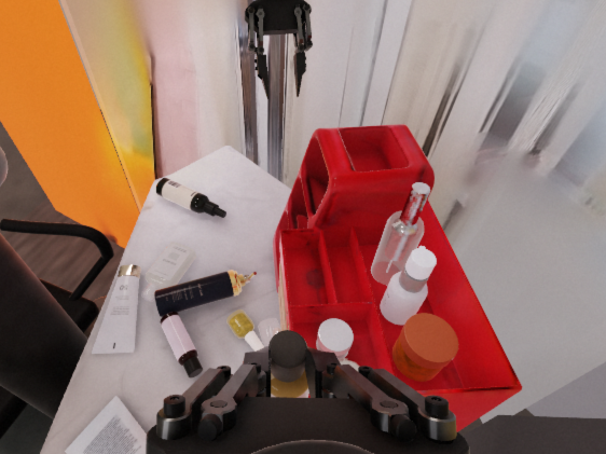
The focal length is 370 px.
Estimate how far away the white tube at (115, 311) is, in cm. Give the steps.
Real span ~ 12.0 cm
Opposite edges: (112, 353), (119, 277)
Span in pixels = sqrt((119 - 112)**2 + (353 - 277)**2) = 76 px
Depth = focal length * real span / span in pixels = 370 * 12.0 / 76 = 58.4 cm
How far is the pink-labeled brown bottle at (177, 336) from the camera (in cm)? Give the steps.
Real span ~ 7.8 cm
Opposite edges: (166, 313), (188, 359)
Span in pixels = sqrt((188 - 166)**2 + (359 - 313)**2) = 51 px
Depth = focal length * real span / span in pixels = 370 * 7.8 / 51 = 56.6 cm
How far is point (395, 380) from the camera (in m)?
0.130
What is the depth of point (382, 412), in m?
0.107
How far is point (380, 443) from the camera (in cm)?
10.2
